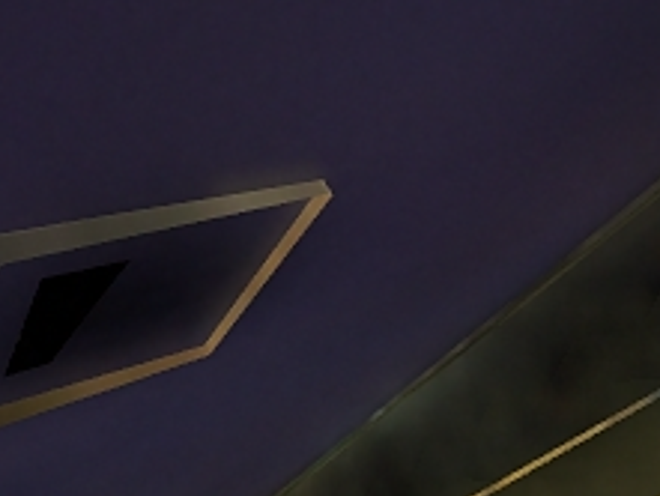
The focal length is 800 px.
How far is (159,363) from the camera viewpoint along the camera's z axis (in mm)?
359

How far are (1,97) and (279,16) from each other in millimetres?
71

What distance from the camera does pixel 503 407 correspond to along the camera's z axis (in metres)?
0.726

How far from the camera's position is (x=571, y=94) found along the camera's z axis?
35.1cm

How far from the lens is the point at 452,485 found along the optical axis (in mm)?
786

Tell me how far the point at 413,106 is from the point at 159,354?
0.531ft

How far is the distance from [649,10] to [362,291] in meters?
0.193

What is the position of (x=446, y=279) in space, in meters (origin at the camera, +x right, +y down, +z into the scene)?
(0.071, 0.020, 0.508)

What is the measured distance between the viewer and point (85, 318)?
0.931 feet

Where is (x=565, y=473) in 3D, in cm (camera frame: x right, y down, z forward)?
(19.4, 18.9, 69.1)

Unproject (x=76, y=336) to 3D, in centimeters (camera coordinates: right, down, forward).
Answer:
(-9.7, 3.3, 29.3)

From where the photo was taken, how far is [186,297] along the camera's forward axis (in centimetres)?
31.7

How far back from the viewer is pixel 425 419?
0.797 meters

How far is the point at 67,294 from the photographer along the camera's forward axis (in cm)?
26.0

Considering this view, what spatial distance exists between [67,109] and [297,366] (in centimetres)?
33.5

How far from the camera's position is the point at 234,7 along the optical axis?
18.8 centimetres
